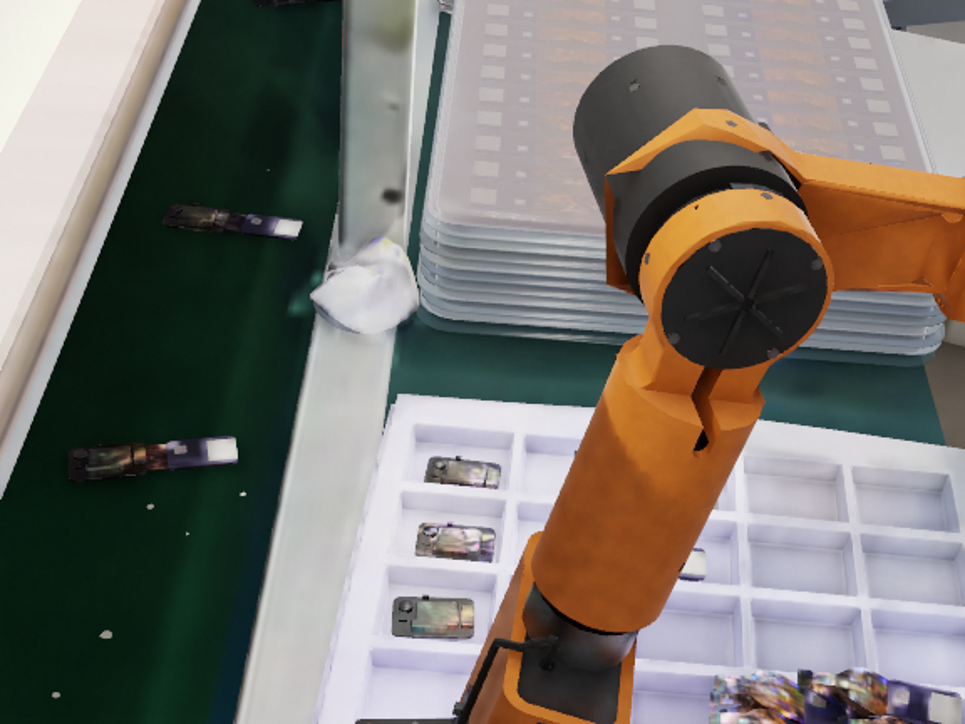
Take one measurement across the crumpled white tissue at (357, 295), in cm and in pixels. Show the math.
Actual size ≈ 6.2 cm
Opposite edges: (321, 316), (410, 266)
Size in the image = √((410 - 321)² + (316 - 266)²) = 102 px
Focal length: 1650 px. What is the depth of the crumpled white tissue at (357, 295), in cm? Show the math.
Distance from the camera = focal length × actual size / size in the image = 1650 × 6.2 / 102 = 100.3 cm
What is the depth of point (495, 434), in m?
0.90
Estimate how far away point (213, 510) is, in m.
0.86
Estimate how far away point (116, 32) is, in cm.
36.5
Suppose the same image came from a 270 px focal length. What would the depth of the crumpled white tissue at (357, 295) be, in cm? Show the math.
Distance from the camera = focal length × actual size / size in the image = 270 × 6.2 / 102 = 16.4 cm
